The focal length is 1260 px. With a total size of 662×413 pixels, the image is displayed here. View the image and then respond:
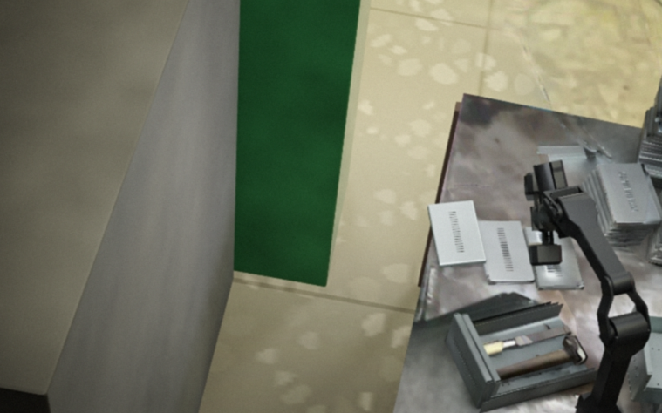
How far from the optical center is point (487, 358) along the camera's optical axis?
2513 mm

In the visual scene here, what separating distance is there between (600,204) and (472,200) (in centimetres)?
29.1

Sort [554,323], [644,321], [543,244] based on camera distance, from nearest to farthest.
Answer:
[644,321] → [543,244] → [554,323]

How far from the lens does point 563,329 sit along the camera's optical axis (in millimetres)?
2701

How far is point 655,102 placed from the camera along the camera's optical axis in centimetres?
305.8

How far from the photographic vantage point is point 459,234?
2.824m

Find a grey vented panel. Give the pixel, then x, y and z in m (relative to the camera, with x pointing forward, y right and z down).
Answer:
[437,217], at (2.857, 0.241, 0.025)

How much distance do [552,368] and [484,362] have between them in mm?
208

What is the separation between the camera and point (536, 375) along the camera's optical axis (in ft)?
8.620

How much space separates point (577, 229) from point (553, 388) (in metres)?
0.425

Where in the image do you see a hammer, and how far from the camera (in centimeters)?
[574, 355], 263.2 centimeters

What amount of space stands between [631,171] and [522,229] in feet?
0.936

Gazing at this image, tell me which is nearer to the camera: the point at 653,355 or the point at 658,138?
the point at 653,355

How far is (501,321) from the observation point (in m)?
2.662

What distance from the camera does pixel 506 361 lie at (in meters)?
2.643

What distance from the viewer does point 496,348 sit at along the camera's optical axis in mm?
2633

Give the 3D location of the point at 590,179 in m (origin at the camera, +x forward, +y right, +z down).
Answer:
(2.924, 0.601, -0.064)

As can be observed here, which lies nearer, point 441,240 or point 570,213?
point 570,213

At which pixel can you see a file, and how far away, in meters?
(524, 340), 2.665 meters

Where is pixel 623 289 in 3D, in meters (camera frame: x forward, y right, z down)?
(2.229, 0.515, 0.147)
